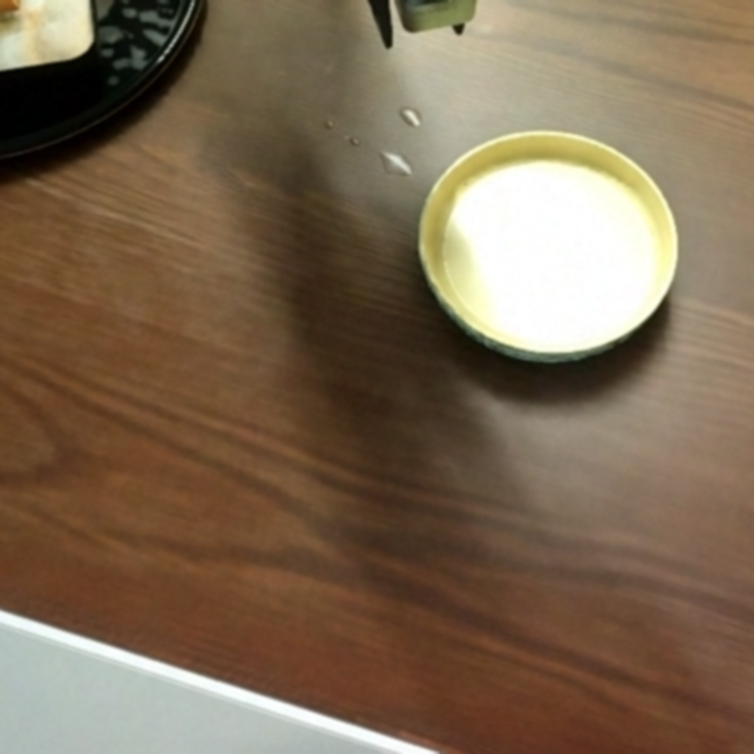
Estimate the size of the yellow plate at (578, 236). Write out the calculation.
Actual size ≈ 18.7 cm
Edge pixels: (420, 242), (677, 242)
Size in pixels = 677 − 420 = 257 px
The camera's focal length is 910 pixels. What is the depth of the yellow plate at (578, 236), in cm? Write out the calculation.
Distance = focal length × actual size / size in pixels = 910 × 18.7 / 257 = 66.2 cm
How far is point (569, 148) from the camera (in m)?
0.700
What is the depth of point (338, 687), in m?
0.569
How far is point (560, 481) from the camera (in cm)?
62.5
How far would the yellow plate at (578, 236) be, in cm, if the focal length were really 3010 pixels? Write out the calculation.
Distance = focal length × actual size / size in pixels = 3010 × 18.7 / 257 = 219.0 cm
